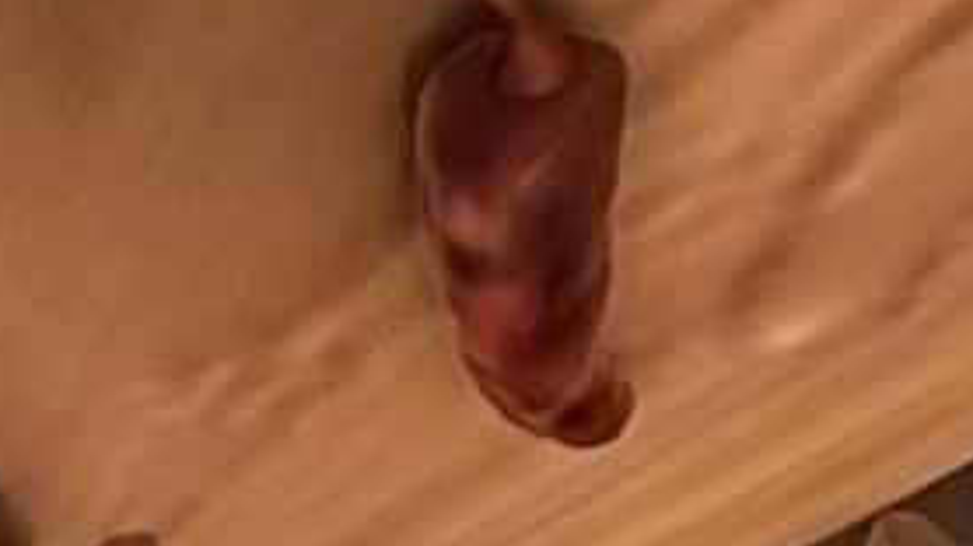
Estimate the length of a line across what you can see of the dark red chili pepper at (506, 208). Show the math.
Real size ≈ 3.6 cm
Edge pixels: (417, 210), (612, 206)
Size in the image = √((612 - 417)² + (210 - 206)²) = 195 px
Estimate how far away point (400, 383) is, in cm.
24.5
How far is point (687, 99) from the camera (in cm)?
17.1
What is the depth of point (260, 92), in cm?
15.5
